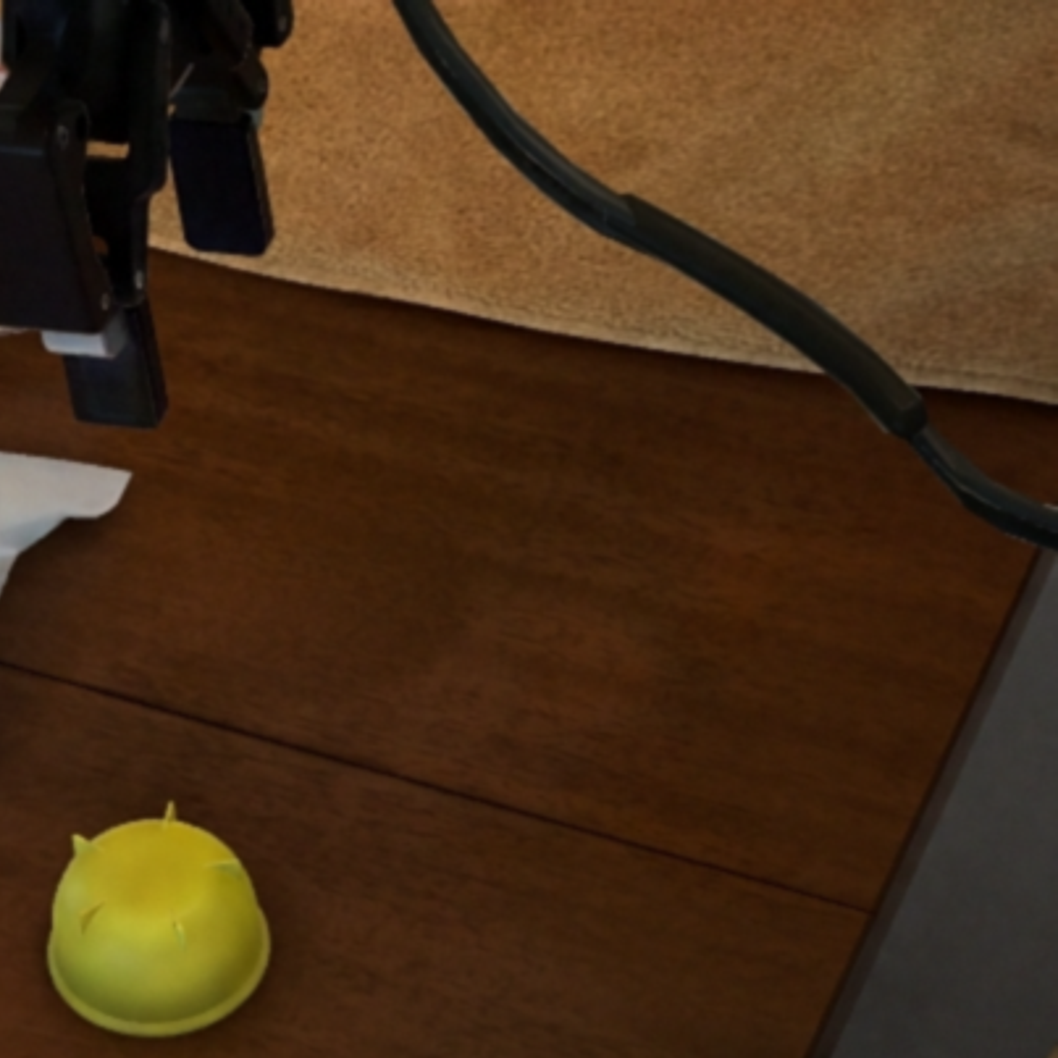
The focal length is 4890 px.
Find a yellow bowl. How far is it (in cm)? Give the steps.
Position in the image: (169, 886)
Opposite edges: (48, 963), (254, 891)
Size in pixels = √((254 - 48)² + (963 - 891)²) = 218 px
Real size ≈ 6.0 cm
Depth = focal length · real size / size in pixels = 4890 · 6.0 / 218 = 134.6 cm
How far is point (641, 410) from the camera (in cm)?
145.1
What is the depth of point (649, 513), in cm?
142.2
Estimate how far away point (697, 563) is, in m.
1.41
